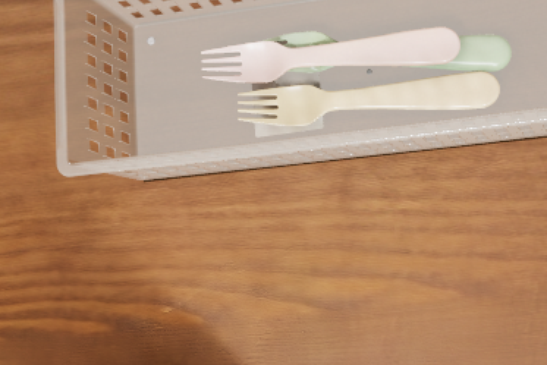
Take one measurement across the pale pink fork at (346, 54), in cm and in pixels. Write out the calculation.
True span ≈ 13.7 cm
Endpoints: (241, 63), (460, 45)
Apparent span = √((460 − 241)² + (63 − 45)²) = 220 px
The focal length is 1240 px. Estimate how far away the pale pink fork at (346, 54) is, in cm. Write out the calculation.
Distance from the camera = focal length × true span / apparent span = 1240 × 13.7 / 220 = 77.2 cm
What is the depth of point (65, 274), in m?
0.796
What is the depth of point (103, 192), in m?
0.799
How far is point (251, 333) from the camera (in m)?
0.756
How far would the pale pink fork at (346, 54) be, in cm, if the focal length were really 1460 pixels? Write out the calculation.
Distance from the camera = focal length × true span / apparent span = 1460 × 13.7 / 220 = 90.9 cm
